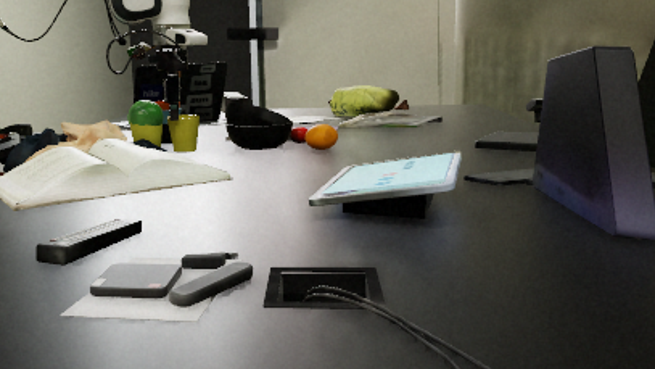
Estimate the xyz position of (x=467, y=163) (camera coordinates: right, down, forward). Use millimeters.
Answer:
(281, -41, 1472)

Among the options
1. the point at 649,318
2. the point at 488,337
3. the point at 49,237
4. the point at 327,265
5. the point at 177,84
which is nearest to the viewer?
the point at 488,337

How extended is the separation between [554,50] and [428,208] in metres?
2.08

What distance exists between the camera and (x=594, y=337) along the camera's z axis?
616mm

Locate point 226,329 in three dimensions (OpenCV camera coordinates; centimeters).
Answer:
(-9.1, 13.0, 62.9)

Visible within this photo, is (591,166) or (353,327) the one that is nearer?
(353,327)

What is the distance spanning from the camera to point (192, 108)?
2.22m

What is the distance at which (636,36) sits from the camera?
2841mm

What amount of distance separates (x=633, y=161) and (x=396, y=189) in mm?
293

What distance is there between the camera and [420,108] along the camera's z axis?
8.661 feet

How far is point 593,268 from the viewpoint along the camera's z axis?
800mm

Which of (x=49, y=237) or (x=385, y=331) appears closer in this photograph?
(x=385, y=331)

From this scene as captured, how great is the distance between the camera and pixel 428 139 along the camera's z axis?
72.22 inches

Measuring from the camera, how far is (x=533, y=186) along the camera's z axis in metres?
1.22

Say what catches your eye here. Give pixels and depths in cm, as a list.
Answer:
- tablet [388,189]: 98.6 cm
- open white book [53,168]: 122.5 cm
- yellow cup [185,140]: 167.2 cm
- white paper [111,305]: 68.2 cm
- black bowl [256,137]: 166.9 cm
- dark box [602,184]: 95.1 cm

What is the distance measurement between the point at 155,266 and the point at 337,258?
0.698 feet

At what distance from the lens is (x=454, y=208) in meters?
1.08

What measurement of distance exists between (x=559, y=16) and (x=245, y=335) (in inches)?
103.19
